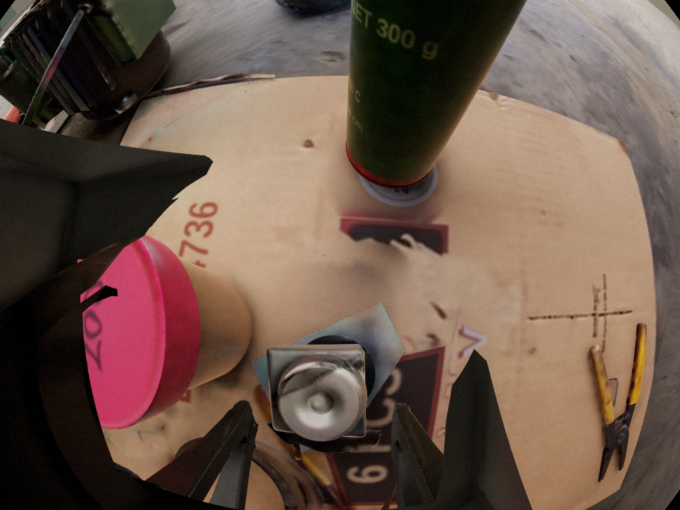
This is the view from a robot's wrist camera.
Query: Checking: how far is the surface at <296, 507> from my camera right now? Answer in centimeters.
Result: 12.8 cm, roughly.
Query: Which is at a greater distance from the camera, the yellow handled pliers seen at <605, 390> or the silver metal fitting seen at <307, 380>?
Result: That's the yellow handled pliers.
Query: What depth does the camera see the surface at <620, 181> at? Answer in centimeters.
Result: Estimated at 18.8 cm.
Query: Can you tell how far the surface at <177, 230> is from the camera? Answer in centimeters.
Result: Roughly 18.1 cm from the viewpoint.
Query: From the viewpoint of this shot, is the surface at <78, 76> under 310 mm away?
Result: Yes.
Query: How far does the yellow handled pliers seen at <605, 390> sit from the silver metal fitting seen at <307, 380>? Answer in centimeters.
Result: Straight line: 23.2 cm.
